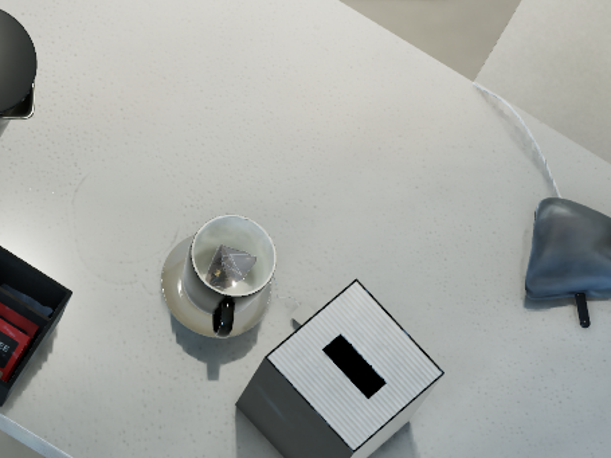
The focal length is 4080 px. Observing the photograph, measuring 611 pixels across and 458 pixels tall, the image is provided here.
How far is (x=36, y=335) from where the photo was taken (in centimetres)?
414.0

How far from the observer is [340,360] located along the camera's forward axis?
422.3 centimetres

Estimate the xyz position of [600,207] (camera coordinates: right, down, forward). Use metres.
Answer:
(0.316, -0.023, 4.351)

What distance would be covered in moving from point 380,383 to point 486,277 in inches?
7.00

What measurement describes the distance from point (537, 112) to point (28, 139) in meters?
0.553

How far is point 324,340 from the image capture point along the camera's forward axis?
406.4 centimetres

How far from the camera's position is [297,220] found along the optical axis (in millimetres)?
4272

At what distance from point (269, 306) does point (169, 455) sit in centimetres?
19.7

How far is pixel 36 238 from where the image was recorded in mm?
4205

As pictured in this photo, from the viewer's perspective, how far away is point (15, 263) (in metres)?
4.104

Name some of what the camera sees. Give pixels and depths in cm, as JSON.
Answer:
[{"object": "cup", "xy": [214, 237], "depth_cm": 419.1}]

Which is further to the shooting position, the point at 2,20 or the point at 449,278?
the point at 449,278

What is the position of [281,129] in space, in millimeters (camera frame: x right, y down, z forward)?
(-25, -105, 4305)

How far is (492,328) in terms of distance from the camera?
4.275 meters

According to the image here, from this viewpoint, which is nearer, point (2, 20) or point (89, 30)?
point (2, 20)

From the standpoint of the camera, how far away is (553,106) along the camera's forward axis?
4.381 meters

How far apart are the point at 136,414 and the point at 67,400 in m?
0.071
